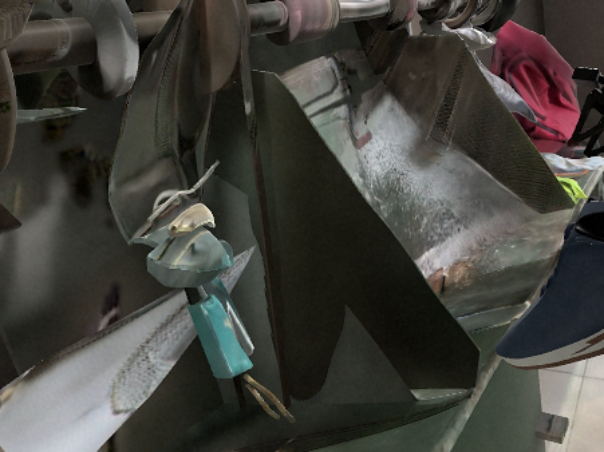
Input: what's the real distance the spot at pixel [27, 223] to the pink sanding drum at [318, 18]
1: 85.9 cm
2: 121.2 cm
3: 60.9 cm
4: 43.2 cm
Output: 4
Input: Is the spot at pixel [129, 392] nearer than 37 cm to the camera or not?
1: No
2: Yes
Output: 1
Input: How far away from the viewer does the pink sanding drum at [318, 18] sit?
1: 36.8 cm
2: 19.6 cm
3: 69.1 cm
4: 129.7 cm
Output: 3
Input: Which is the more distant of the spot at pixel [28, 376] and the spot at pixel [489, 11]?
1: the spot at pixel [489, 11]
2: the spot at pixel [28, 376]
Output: 1
